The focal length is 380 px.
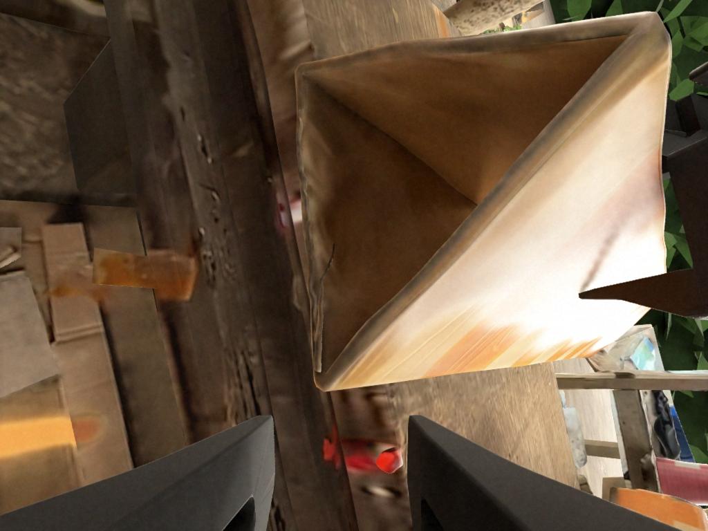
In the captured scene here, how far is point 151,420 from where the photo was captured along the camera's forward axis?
0.349 m

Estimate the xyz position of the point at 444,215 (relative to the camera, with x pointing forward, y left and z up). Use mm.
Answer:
(256, -61, 34)

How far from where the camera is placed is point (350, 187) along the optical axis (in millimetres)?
178

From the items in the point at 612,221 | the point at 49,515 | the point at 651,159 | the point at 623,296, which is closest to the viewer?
the point at 49,515

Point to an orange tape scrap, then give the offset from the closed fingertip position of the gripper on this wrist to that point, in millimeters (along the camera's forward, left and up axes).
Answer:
(131, 269), offset (151, 130, 33)

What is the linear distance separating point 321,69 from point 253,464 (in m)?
0.153

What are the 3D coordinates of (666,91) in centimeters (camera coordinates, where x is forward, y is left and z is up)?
(10.6, -8.8, 4.9)

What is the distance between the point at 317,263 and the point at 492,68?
0.088 meters

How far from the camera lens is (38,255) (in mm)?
307

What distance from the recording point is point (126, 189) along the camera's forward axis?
14.42 inches

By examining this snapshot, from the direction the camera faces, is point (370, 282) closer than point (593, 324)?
Yes

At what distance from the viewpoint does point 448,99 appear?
15.1 centimetres

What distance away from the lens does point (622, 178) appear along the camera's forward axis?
0.136 metres

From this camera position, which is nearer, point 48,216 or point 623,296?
point 623,296

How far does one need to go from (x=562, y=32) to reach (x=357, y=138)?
0.109 m

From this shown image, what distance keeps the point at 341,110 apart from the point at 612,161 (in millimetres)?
120

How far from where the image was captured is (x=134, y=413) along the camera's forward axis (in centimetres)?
33.9

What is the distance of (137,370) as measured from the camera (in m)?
0.347
